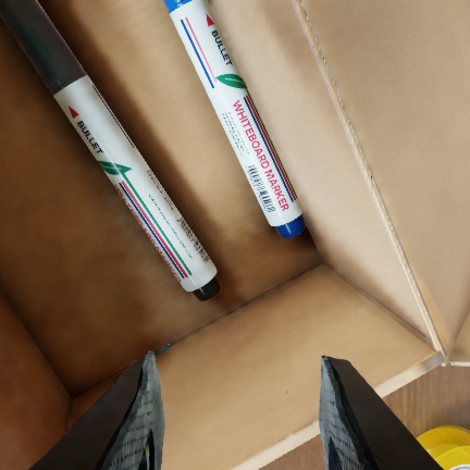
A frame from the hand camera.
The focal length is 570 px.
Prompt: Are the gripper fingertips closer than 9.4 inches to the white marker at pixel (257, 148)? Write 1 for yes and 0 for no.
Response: 1

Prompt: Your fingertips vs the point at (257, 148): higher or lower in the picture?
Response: lower

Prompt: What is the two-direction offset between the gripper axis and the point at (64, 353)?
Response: left: 3.1 inches / down: 3.7 inches

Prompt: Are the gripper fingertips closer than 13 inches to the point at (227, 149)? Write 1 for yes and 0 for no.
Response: 1

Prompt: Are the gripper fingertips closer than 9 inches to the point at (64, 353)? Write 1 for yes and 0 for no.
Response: 1

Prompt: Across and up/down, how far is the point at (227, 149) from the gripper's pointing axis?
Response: left: 0.4 inches / down: 0.6 inches

